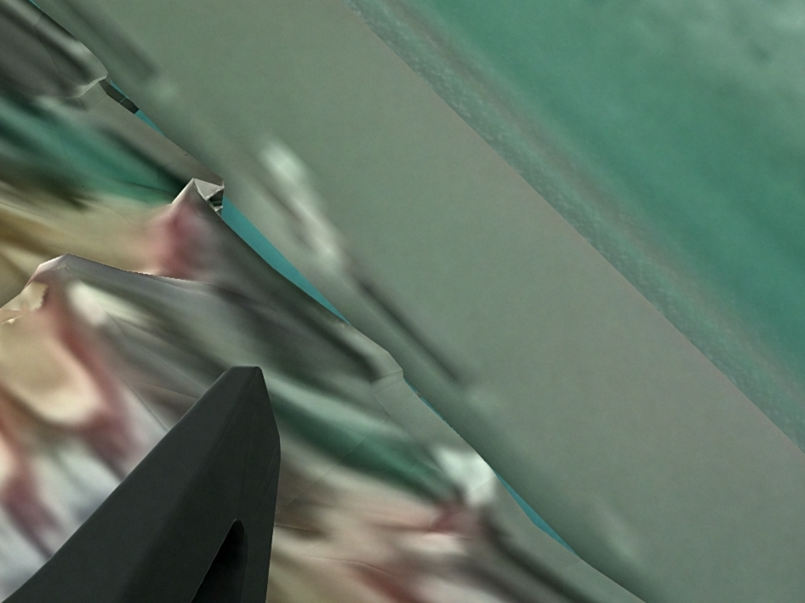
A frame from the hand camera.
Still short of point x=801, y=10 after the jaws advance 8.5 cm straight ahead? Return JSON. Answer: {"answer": true}
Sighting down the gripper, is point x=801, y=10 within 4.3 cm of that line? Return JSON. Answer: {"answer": false}
